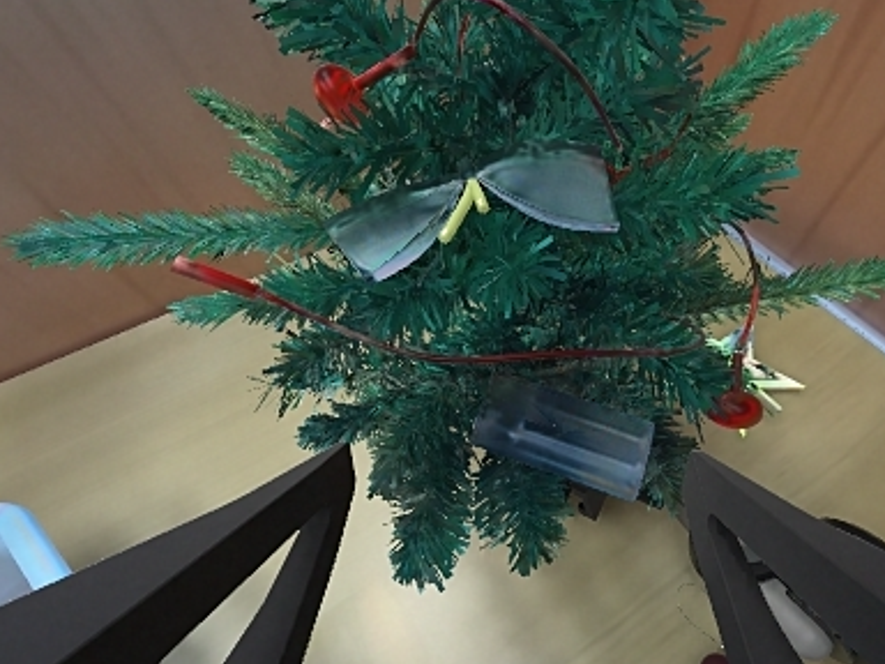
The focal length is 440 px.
how far do my fingers have to go to hit the bow near (362, 234), each way

0.048 m left / 0.048 m up / 0.047 m forward

lateral offset of the spot at (540, 411) from the gripper fingers?

0.009 m right

